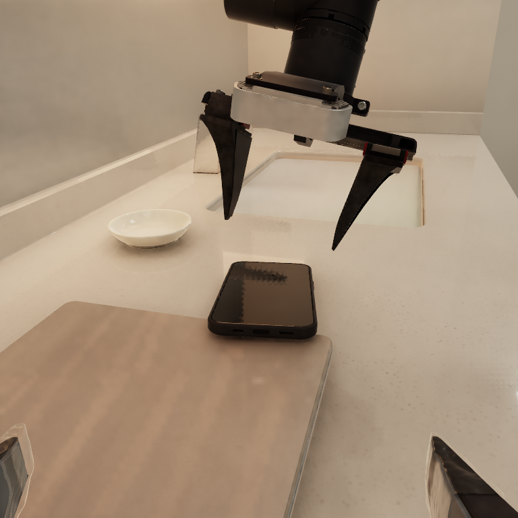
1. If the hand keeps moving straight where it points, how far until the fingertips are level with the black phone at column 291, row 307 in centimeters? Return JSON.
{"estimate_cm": 25.8}
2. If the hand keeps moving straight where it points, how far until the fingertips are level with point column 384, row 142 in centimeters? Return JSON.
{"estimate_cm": 30.3}
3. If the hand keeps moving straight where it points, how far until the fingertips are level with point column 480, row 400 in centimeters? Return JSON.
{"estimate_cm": 18.8}
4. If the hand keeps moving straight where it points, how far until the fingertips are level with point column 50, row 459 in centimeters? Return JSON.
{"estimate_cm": 10.7}
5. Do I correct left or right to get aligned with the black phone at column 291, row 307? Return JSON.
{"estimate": "right"}
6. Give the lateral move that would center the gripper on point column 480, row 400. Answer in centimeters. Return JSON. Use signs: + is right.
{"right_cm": 14.9}
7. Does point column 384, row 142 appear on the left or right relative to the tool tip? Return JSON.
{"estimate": "right"}
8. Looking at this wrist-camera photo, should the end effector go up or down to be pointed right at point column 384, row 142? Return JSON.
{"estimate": "up"}
